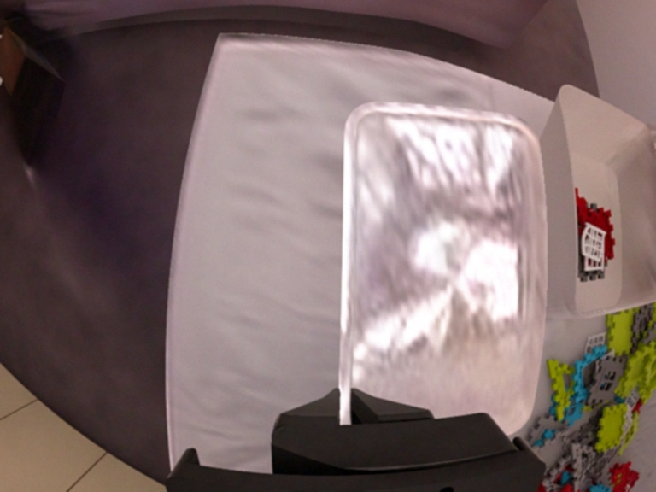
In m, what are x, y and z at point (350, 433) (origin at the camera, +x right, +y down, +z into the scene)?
(0.007, 0.055, 0.085)

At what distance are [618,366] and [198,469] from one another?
1.285 ft

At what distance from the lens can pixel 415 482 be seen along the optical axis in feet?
0.204

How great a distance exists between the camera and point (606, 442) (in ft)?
0.736

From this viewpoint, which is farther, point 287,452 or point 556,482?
point 556,482

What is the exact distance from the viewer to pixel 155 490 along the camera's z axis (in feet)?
2.854

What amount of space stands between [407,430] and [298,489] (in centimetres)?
3.9

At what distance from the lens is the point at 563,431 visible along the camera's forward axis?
0.237m

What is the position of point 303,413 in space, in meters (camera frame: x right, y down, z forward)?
(-0.008, 0.054, 0.096)

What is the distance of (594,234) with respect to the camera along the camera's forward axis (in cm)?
22.9

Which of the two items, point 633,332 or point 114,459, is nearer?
point 633,332

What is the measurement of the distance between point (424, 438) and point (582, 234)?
0.256m

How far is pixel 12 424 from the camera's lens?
0.688 meters

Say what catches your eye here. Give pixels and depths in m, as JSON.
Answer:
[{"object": "green gable tile", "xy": [557, 377], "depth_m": 0.246}, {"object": "green notched tile", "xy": [637, 354], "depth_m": 0.227}, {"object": "solid green tile", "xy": [614, 420], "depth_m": 0.232}]

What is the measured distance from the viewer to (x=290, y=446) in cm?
8.0

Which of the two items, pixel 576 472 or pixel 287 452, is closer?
pixel 287 452

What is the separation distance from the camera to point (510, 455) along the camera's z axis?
0.216ft
